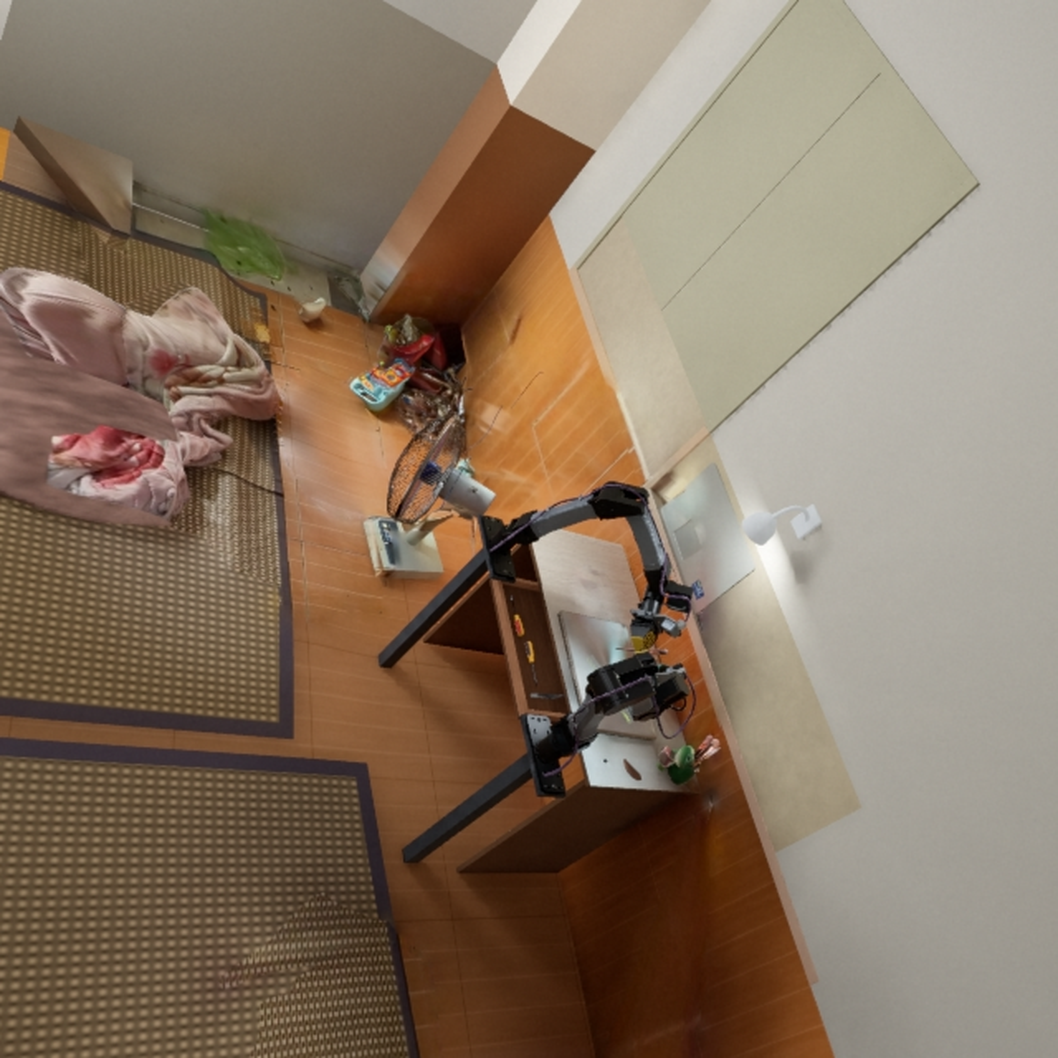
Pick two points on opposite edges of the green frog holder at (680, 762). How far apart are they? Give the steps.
Physical size ≈ 10.7 cm
Endpoints: (663, 747), (694, 775)
Size in pixels = sqrt((694 - 663)^2 + (775 - 747)^2) = 42 px
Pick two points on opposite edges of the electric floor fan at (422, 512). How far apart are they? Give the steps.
Physical size ≈ 49.6 cm
Endpoints: (377, 576), (461, 457)
Size in pixels = sqrt((461 - 377)^2 + (576 - 457)^2) = 146 px
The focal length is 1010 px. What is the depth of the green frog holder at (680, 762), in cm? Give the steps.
Distance from the camera = focal length * physical size / size in pixels = 1010 * 10.7 / 42 = 257.3 cm
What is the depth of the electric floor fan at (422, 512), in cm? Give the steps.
Distance from the camera = focal length * physical size / size in pixels = 1010 * 49.6 / 146 = 343.1 cm
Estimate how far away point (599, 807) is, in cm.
269.7
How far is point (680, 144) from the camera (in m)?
3.342
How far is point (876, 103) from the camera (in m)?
2.687
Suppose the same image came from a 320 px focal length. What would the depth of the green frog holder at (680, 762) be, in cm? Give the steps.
Distance from the camera = focal length * physical size / size in pixels = 320 * 10.7 / 42 = 81.5 cm
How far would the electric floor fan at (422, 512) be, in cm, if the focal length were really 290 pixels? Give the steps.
Distance from the camera = focal length * physical size / size in pixels = 290 * 49.6 / 146 = 98.5 cm
